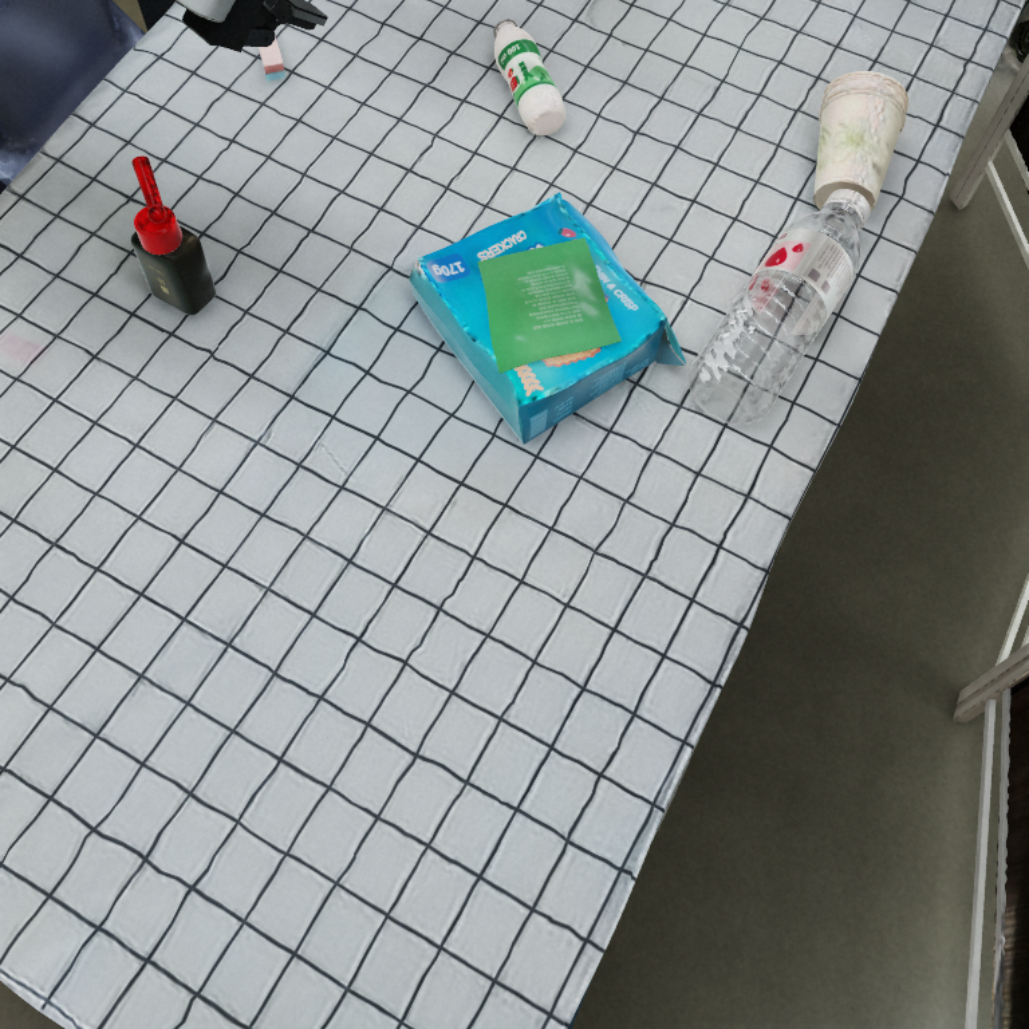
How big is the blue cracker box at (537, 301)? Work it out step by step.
Real span ≈ 16.1 cm
Opposite edges: (498, 222), (588, 403)
Apparent span = √((588 - 498)² + (403 - 222)²) = 202 px
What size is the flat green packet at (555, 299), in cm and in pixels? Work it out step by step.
Real span ≈ 8.9 cm
Opposite edges: (489, 317), (601, 288)
Apparent span = √((601 - 489)² + (317 - 288)²) = 116 px
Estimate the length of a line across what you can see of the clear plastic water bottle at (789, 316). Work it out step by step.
Real span ≈ 6.6 cm
Opposite edges: (743, 287), (817, 334)
Apparent span = √((817 - 743)² + (334 - 287)²) = 88 px
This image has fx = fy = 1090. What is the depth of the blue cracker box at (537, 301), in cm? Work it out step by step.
Distance = focal length · real span / apparent span = 1090 · 16.1 / 202 = 86.9 cm
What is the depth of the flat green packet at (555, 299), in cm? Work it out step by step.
Distance = focal length · real span / apparent span = 1090 · 8.9 / 116 = 83.6 cm
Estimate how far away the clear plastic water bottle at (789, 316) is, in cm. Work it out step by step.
Distance = focal length · real span / apparent span = 1090 · 6.6 / 88 = 81.8 cm
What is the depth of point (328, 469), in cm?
81.6
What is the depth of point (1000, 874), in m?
1.245
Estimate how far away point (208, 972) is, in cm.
66.5
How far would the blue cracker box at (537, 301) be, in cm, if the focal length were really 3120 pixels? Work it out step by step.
Distance = focal length · real span / apparent span = 3120 · 16.1 / 202 = 248.7 cm
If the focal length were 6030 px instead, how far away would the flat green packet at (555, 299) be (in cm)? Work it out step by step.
Distance = focal length · real span / apparent span = 6030 · 8.9 / 116 = 462.6 cm
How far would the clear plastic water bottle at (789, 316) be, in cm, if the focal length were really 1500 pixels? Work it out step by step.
Distance = focal length · real span / apparent span = 1500 · 6.6 / 88 = 112.5 cm
